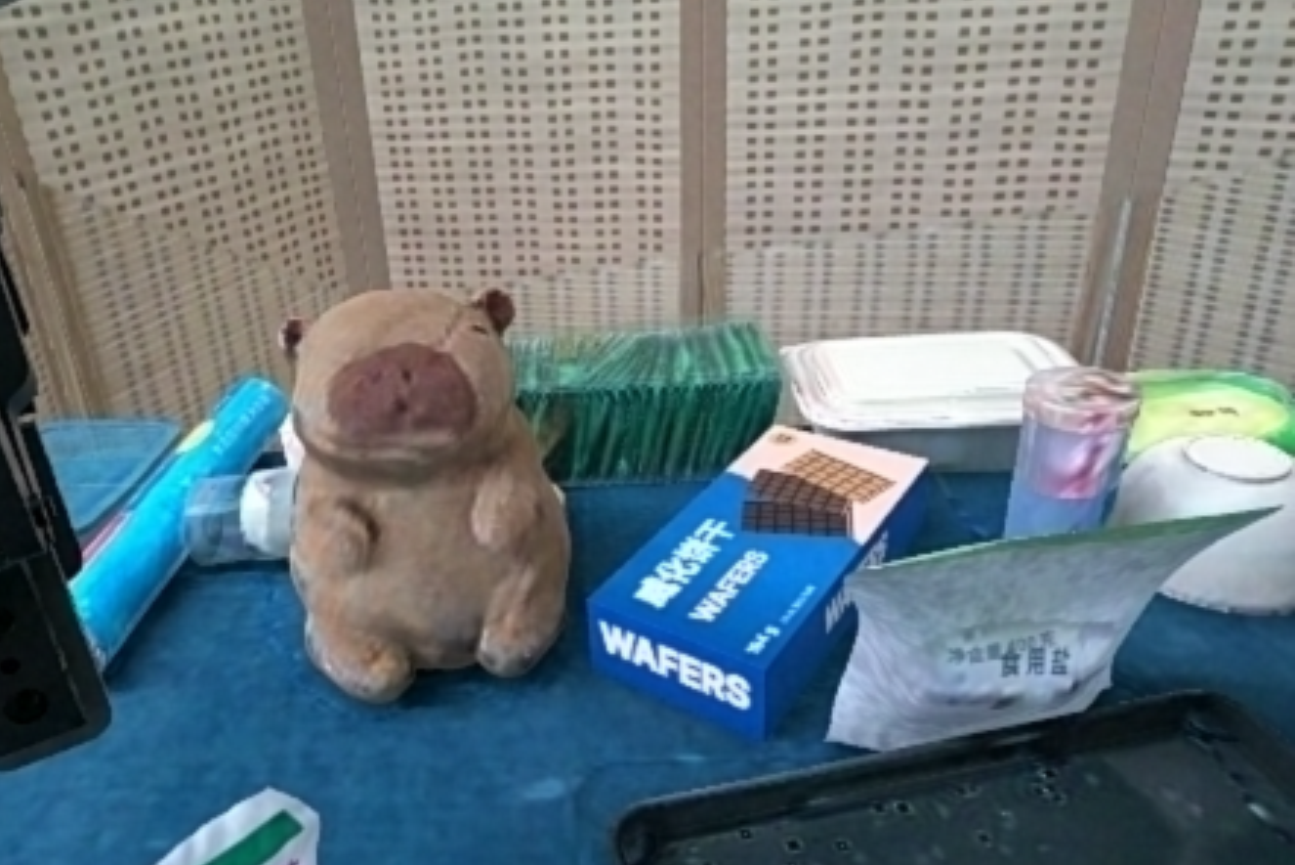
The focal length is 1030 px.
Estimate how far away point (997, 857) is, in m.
0.40
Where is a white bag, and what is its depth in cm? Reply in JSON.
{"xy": [982, 628], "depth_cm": 40.6}
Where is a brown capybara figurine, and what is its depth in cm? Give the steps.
Location: (470, 523)
Edges: (377, 290), (453, 668)
Apparent span = sqrt((453 - 377)^2 + (668 - 290)^2) = 386 px
True span: about 19.0 cm
Depth = focal length * true span / apparent span = 1030 * 19.0 / 386 = 50.7 cm
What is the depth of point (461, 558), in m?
0.49
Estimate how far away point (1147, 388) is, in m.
0.67
